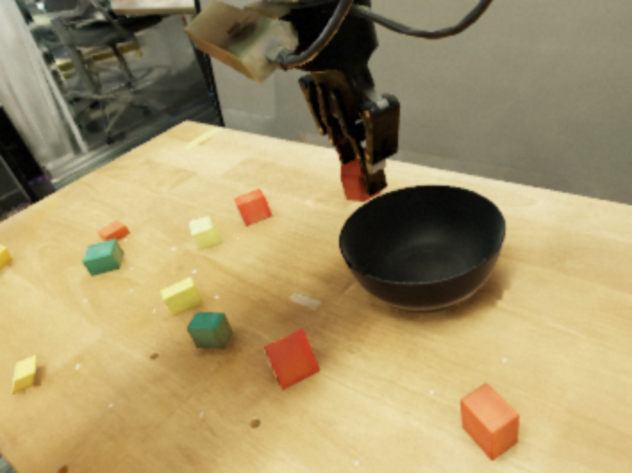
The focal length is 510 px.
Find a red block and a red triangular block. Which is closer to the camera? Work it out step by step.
Red block: pixel (493, 420), depth ≈ 37.2 cm
Red triangular block: pixel (291, 359), depth ≈ 47.5 cm
Comparison: 37.2 < 47.5
Answer: red block
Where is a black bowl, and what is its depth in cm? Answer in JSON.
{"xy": [466, 231], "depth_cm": 58.0}
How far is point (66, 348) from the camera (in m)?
0.574
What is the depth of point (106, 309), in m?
0.618
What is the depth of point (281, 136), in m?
1.436
